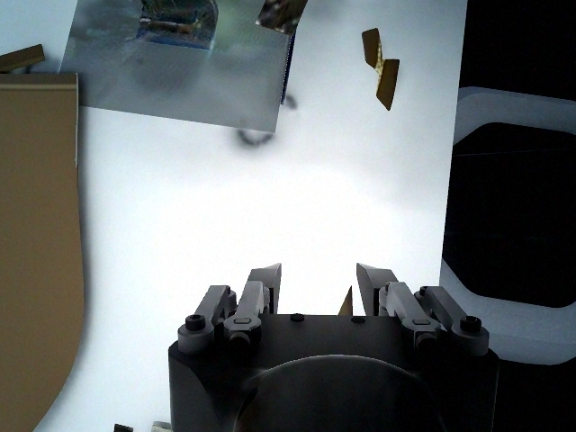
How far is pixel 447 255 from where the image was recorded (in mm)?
727

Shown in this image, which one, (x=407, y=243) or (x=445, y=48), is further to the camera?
(x=445, y=48)

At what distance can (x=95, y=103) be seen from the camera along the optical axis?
335 millimetres

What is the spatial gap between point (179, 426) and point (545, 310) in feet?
2.486

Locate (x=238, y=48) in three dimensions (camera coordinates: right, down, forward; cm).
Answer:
(-3.9, -13.2, 33.7)

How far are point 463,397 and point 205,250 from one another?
23.3cm

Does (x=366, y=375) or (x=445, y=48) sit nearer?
(x=366, y=375)

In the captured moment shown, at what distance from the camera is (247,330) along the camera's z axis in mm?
119

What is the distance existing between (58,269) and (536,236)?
23.58 inches

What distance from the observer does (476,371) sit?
110 millimetres

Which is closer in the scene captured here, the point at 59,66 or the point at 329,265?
the point at 329,265

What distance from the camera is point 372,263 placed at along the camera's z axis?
307mm

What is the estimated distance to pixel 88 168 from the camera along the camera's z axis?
327 millimetres

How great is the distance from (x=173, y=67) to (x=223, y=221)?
130 millimetres

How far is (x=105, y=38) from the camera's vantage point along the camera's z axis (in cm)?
34.3

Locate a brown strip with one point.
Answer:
(391, 74)

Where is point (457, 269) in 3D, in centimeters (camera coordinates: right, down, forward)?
(28.9, 9.1, 72.2)

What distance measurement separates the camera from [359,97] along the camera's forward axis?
0.327 metres
